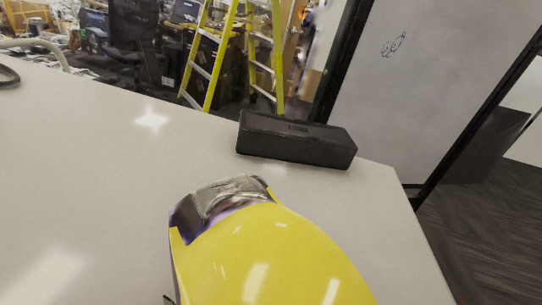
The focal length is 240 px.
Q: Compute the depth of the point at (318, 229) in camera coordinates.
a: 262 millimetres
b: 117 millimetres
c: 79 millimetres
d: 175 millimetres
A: c
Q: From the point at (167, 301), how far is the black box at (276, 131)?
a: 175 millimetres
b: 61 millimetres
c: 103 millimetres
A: a
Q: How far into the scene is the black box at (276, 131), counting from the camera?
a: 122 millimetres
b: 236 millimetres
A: b
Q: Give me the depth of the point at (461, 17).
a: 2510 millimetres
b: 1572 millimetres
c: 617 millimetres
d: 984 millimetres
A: c
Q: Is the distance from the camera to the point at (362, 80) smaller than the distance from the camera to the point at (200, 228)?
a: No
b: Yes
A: a
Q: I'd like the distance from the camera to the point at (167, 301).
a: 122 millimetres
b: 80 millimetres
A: b
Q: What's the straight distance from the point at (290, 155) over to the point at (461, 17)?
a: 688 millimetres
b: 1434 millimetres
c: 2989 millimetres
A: a
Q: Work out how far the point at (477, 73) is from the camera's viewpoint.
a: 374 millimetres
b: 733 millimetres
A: b
